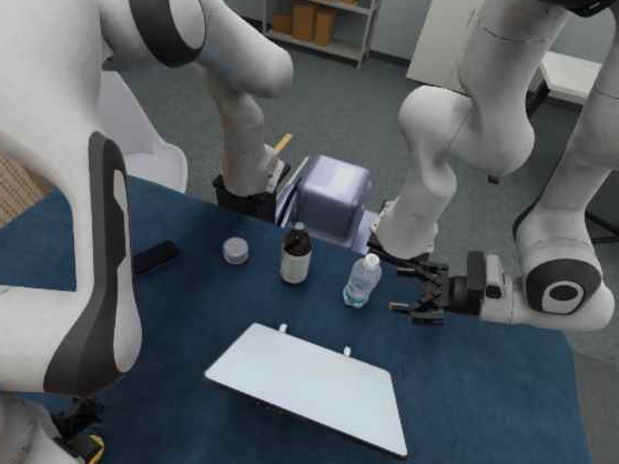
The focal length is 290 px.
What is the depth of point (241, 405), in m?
0.554
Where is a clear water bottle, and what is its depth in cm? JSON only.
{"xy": [354, 292], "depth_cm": 65.2}
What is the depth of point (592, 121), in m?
0.311
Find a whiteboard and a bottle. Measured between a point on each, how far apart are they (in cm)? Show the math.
Whiteboard: pixel (341, 392), depth ≈ 47.1 cm
Bottle: pixel (291, 263), depth ≈ 64.6 cm
Difference in the image plane ≈ 22.1 cm
Depth difference = 64.6 − 47.1 = 17.5 cm
Total distance = √(difference in the image plane² + depth difference²) = √(22.1² + 17.5²) = 28.2 cm
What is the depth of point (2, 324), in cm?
25.0
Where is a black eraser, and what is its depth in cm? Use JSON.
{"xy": [159, 261], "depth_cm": 69.7}
